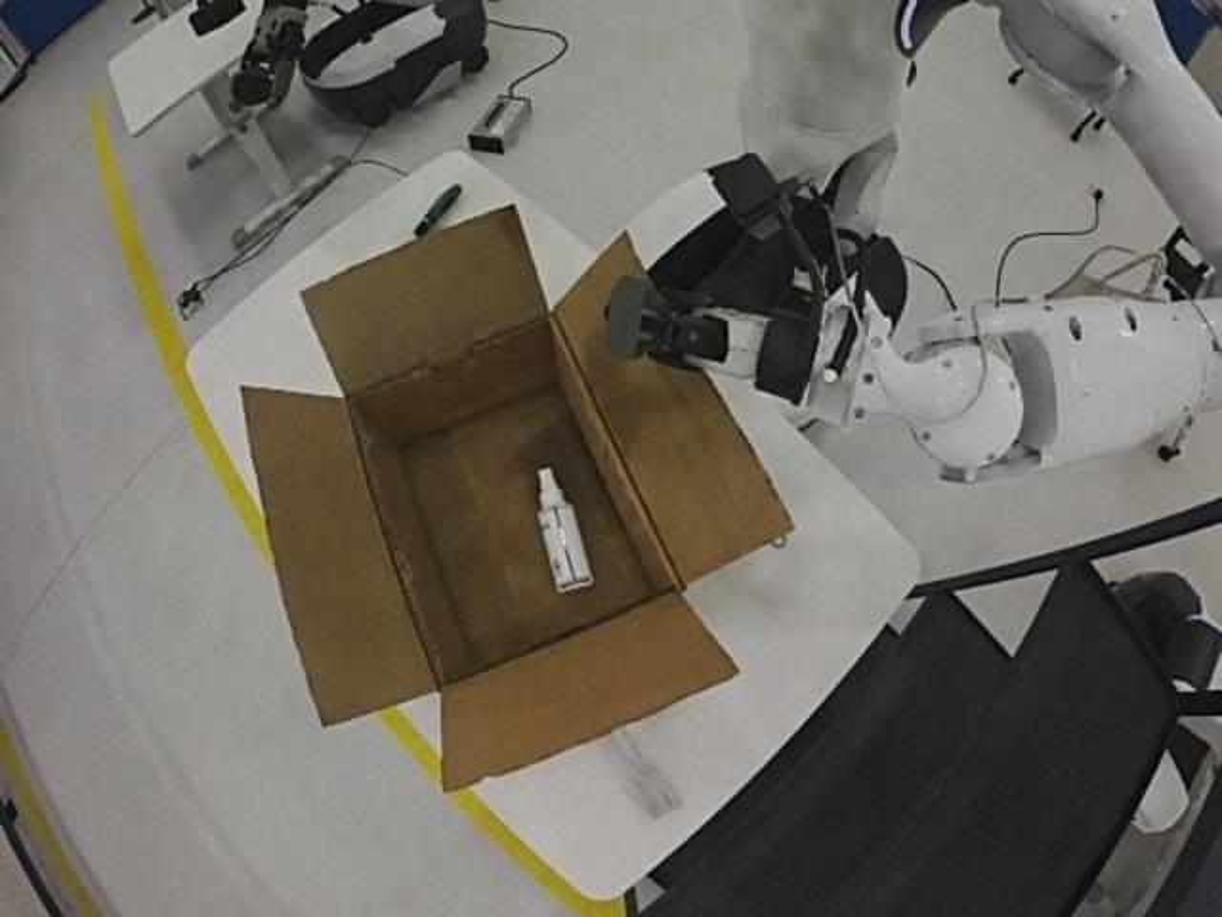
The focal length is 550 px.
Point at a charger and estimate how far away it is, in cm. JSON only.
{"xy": [489, 128], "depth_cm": 161.3}
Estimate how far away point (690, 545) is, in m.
0.459
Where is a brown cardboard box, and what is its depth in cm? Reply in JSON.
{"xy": [455, 358], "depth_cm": 55.1}
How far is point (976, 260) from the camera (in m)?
1.587
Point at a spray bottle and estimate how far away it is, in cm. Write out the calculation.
Location: (564, 539)
Endpoints: (553, 504), (576, 587)
Apparent span = √((576 − 553)² + (587 − 504)²) = 86 px
Actual span ≈ 9.4 cm
Depth = focal length × actual span / apparent span = 550 × 9.4 / 86 = 60.1 cm
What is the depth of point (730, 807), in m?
1.055
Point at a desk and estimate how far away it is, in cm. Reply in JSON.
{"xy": [180, 60], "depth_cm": 100.8}
